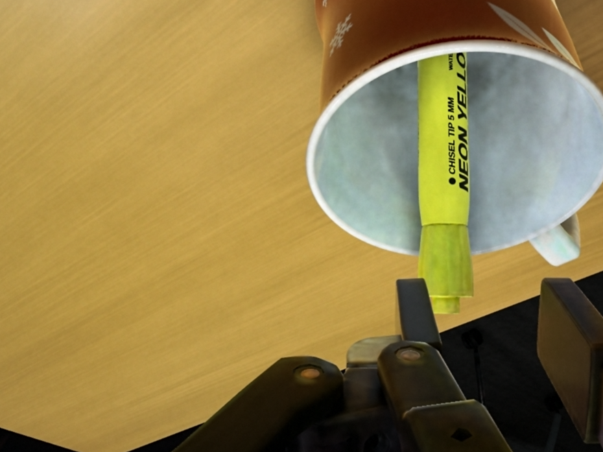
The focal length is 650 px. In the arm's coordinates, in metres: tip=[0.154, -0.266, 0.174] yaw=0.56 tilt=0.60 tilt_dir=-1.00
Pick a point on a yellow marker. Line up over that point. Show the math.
Yellow marker: pixel (448, 159)
Where the gripper would land: (446, 97)
Gap right in the picture ≈ -0.001 m
Gap up in the picture ≈ -0.011 m
Picture right, in the arm's axes = (cos(yaw), sin(yaw)) = (cos(0.56), sin(0.56)) = (0.847, 0.531)
Picture up, in the arm's axes = (-sin(yaw), cos(yaw)) = (-0.531, 0.847)
Move = gap right · picture right + gap up · picture up = -0.001 · (0.847, 0.531) + (-0.011) · (-0.531, 0.847) = (0.005, -0.010) m
Target = tip + move = (0.154, -0.266) + (0.005, -0.010) = (0.159, -0.276) m
Length of the move = √(0.005² + (-0.010)²) = 0.011 m
Already lined up (within 0.02 m)? 0.011 < 0.02, so yes
